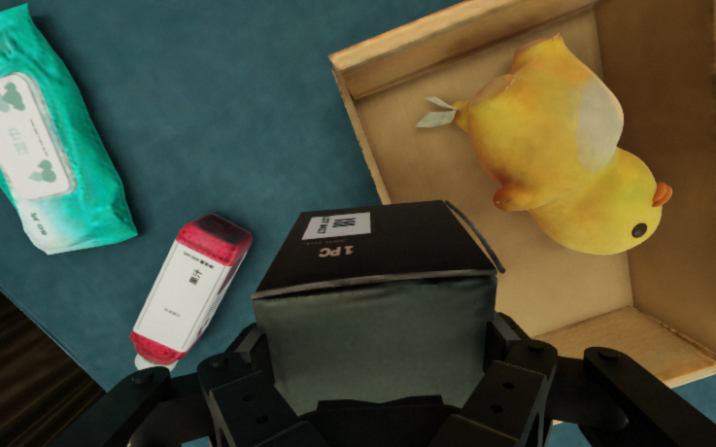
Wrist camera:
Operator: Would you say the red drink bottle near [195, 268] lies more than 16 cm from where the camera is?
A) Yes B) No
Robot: A)
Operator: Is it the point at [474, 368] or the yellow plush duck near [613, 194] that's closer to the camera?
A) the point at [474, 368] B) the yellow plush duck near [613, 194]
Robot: A)
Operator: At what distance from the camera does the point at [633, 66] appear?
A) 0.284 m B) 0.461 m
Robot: A)
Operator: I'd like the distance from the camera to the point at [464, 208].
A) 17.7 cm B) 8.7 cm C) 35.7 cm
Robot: C)
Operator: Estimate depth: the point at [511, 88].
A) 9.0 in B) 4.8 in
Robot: A)
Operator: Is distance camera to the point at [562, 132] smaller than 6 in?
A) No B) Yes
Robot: A)
